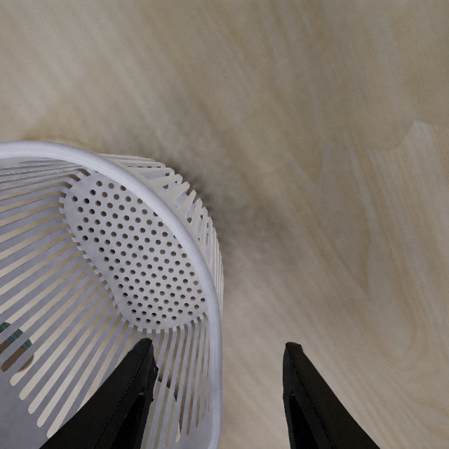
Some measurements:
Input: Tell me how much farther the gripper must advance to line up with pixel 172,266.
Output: 7.6 centimeters
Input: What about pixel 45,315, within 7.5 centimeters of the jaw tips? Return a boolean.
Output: false
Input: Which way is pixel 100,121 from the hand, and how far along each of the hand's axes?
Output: left by 6.8 centimeters, up by 6.7 centimeters, forward by 9.5 centimeters
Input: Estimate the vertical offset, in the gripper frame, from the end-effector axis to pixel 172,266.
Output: down by 2.0 centimeters
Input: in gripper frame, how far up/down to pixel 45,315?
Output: down by 1.5 centimeters
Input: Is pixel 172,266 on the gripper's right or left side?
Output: left
